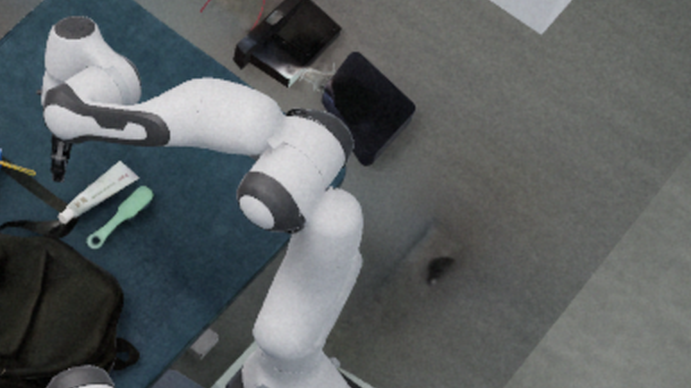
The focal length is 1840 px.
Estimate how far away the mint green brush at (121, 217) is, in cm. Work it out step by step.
Real span ≈ 16.6 cm
Endpoints: (91, 248), (150, 189)
Apparent span = √((150 - 91)² + (248 - 189)²) = 83 px
Distance = focal length × real span / apparent span = 1840 × 16.6 / 83 = 368.0 cm
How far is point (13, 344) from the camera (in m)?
3.383
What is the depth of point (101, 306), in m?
3.441
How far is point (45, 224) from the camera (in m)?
3.537
